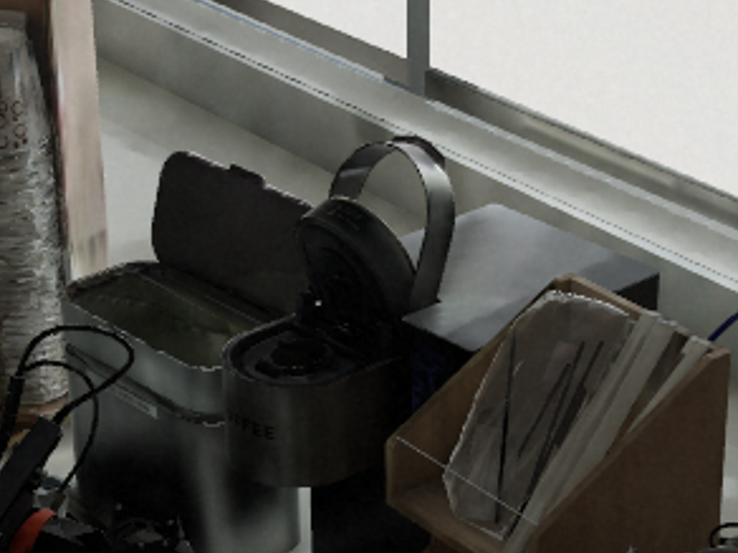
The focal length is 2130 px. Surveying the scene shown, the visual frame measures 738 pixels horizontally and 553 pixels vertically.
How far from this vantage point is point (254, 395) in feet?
5.509

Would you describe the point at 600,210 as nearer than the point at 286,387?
No

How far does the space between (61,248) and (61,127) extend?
156 mm

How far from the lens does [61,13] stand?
207.3cm

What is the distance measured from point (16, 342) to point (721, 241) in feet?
2.573

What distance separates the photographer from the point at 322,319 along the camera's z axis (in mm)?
1783

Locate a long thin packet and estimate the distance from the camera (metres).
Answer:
[625, 400], 1.483 metres

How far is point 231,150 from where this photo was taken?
291.8 cm

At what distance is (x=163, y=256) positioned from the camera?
2.056 meters

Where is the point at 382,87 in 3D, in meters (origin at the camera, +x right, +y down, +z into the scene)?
(0.019, -0.251, 2.838)

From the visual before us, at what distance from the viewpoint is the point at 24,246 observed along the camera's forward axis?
6.957ft

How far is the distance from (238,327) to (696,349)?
61.5 cm

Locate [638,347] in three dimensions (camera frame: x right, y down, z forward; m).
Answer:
(0.191, 0.050, 1.503)

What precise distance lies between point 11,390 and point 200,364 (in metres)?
0.312

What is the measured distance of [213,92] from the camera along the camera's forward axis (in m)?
3.027

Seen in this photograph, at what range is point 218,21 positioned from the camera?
3.095 meters

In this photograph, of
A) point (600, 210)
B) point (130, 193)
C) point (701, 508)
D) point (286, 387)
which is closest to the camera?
point (701, 508)
